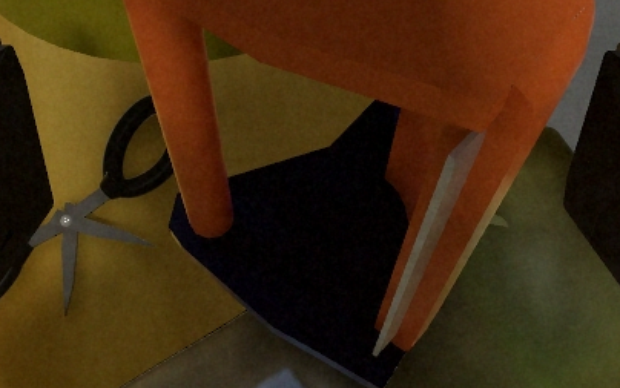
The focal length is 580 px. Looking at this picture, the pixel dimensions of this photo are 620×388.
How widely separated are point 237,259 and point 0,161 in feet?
0.12

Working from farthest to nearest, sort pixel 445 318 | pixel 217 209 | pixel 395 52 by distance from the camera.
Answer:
pixel 445 318
pixel 217 209
pixel 395 52

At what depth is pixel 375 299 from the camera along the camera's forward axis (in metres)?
0.09

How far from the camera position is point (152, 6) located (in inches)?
2.09

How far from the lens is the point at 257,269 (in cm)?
8.8

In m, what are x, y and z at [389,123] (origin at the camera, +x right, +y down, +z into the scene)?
(0.014, -0.013, 0.105)

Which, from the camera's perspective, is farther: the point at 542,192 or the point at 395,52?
the point at 542,192

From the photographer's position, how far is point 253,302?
3.36 inches

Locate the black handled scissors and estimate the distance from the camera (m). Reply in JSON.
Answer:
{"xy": [71, 221], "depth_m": 0.271}

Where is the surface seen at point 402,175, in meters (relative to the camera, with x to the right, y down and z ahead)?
(0.015, -0.003, 0.092)

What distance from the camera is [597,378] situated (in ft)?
0.33

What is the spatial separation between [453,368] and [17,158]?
7.8 centimetres

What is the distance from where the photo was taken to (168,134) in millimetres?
70

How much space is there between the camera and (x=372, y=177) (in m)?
0.10

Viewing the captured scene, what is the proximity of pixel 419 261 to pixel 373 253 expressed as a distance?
3.5 cm

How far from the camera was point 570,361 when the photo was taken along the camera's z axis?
0.10m
